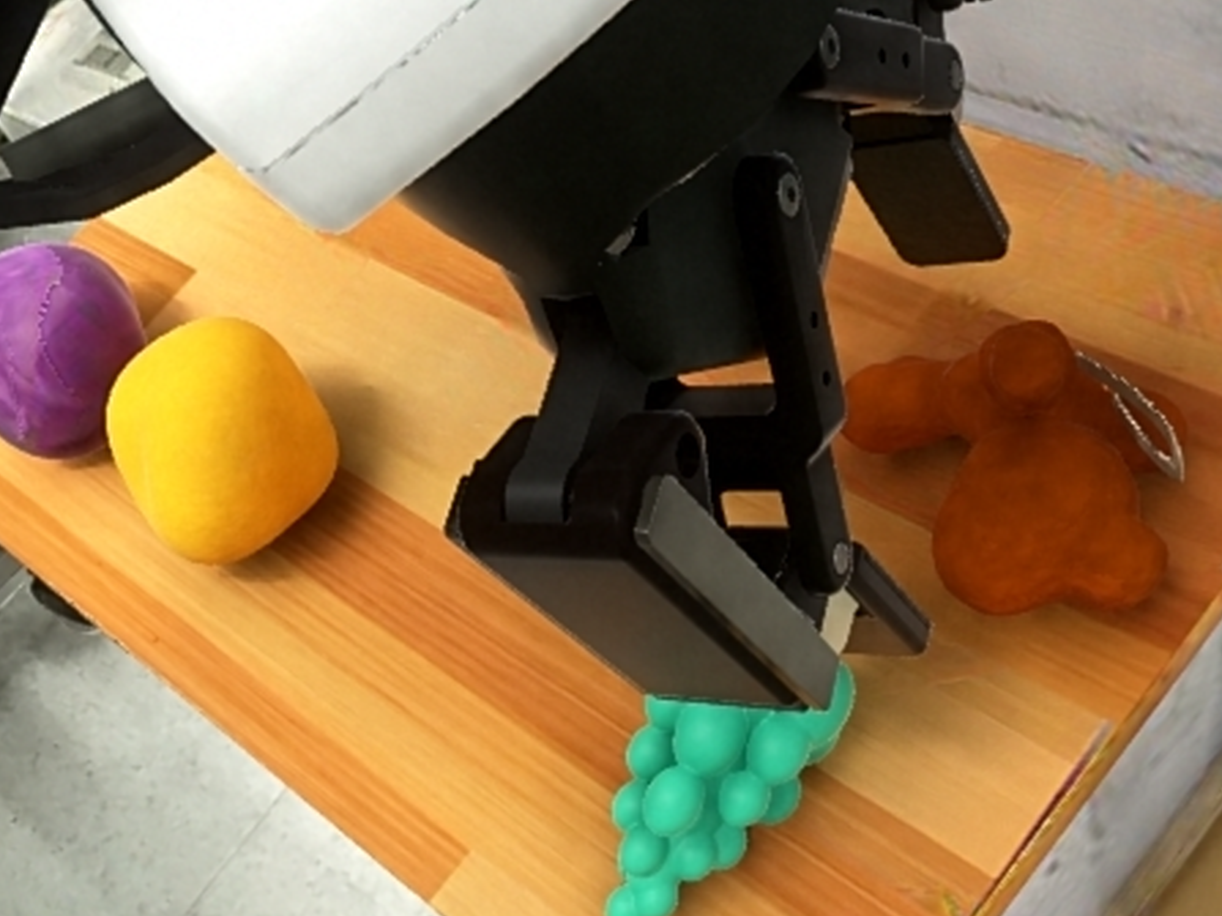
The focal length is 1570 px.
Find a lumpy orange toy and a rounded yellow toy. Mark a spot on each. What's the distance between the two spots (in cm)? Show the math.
Lumpy orange toy: pixel (1056, 447), depth ≈ 31.5 cm
Rounded yellow toy: pixel (200, 386), depth ≈ 39.6 cm
Offset across the image ≈ 19.5 cm
Depth offset = 39.6 - 31.5 = 8.1 cm
Total distance = √(offset across the image² + depth offset²) = √(19.5² + 8.1²) = 21.1 cm
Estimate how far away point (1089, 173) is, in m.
0.392
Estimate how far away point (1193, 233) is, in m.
0.371
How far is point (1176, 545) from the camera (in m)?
0.335
